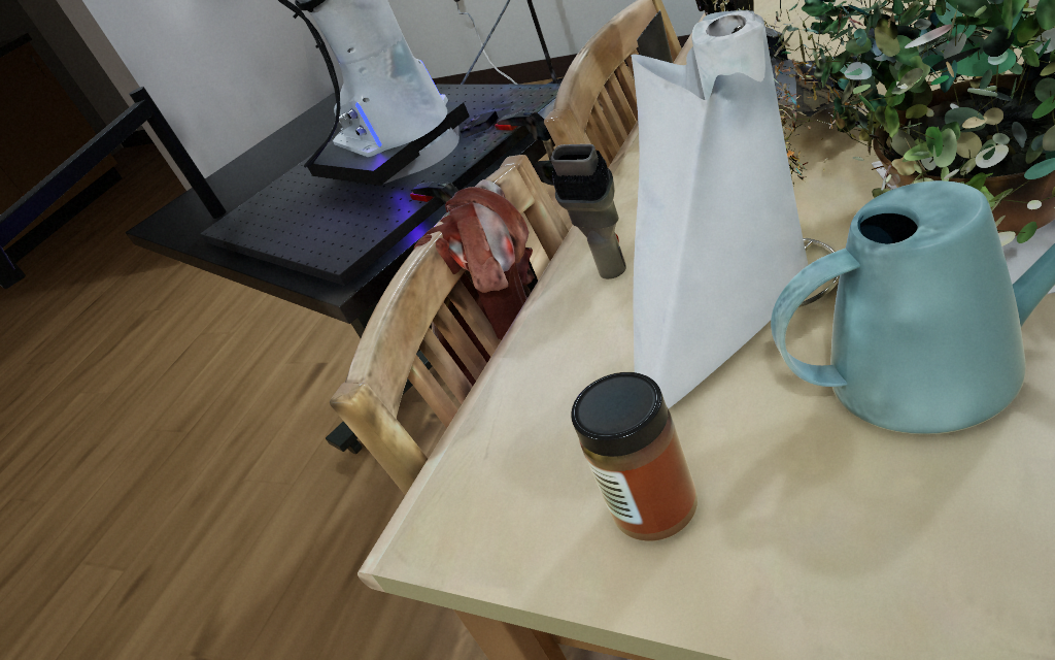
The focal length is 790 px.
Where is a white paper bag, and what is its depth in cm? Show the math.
Location: (721, 167)
Edge pixels: (718, 12), (721, 364)
Size in the image = sqrt((721 - 718)**2 + (364 - 12)**2) = 352 px
Real size ~ 32.3 cm
Depth = focal length * real size / size in the image = 790 * 32.3 / 352 = 72.5 cm
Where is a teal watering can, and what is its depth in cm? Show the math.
Location: (891, 368)
Edge pixels: (851, 412), (992, 211)
Size in the image = sqrt((992 - 851)**2 + (412 - 211)**2) = 246 px
Real size ~ 19.2 cm
Depth = focal length * real size / size in the image = 790 * 19.2 / 246 = 61.7 cm
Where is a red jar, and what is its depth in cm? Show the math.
Location: (656, 494)
Edge pixels: (602, 497), (688, 464)
Size in the image = sqrt((688 - 602)**2 + (497 - 464)**2) = 92 px
Real size ~ 7.3 cm
Depth = focal length * real size / size in the image = 790 * 7.3 / 92 = 62.7 cm
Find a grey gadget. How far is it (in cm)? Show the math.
Location: (581, 182)
Edge pixels: (568, 214), (616, 207)
Size in the image = sqrt((616 - 568)**2 + (214 - 207)**2) = 49 px
Real size ~ 5.7 cm
Depth = focal length * real size / size in the image = 790 * 5.7 / 49 = 91.9 cm
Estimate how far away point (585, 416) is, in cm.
60.2
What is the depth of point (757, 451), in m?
0.682
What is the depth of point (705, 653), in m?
0.562
